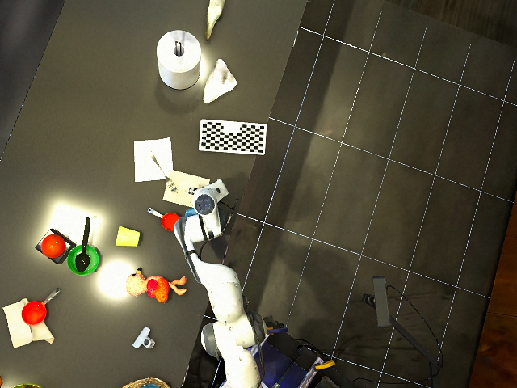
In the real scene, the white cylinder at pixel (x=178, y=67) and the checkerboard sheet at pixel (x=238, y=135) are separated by 1.2ft, point to point.
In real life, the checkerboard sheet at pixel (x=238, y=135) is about 0.9ft long.
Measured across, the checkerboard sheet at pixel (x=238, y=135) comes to 0.4ft.
